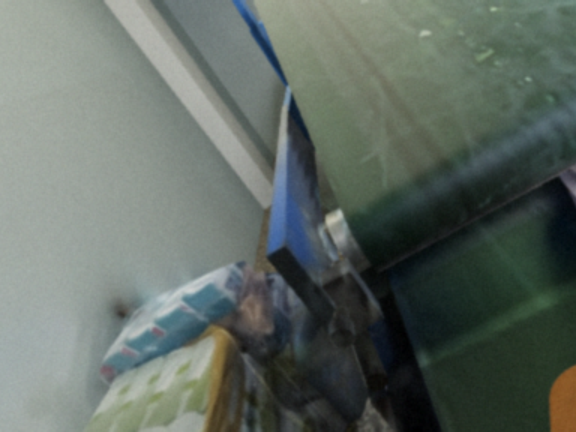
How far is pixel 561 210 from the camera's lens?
0.27m

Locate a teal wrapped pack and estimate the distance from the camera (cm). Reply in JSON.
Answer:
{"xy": [183, 308], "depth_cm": 98.5}

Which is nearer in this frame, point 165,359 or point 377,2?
point 377,2

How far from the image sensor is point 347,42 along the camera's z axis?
0.36m

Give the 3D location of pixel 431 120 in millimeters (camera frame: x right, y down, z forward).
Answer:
(91, -61, 257)

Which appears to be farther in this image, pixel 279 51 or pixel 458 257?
pixel 279 51

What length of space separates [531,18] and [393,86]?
3.74 inches

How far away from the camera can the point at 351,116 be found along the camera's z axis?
0.30m

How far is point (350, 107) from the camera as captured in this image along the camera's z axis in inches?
12.17

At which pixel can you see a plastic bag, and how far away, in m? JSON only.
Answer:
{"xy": [272, 321], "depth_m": 1.032}

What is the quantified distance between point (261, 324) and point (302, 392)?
0.690 feet

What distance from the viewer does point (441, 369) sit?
0.761ft

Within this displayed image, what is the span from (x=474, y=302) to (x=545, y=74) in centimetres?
14.2

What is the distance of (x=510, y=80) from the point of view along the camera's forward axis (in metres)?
0.24

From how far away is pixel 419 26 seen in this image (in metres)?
0.32

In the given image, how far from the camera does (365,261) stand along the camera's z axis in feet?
0.87

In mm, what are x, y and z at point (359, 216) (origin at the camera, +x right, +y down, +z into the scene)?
(44, 0, 249)

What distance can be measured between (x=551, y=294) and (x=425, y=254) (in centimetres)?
10.7
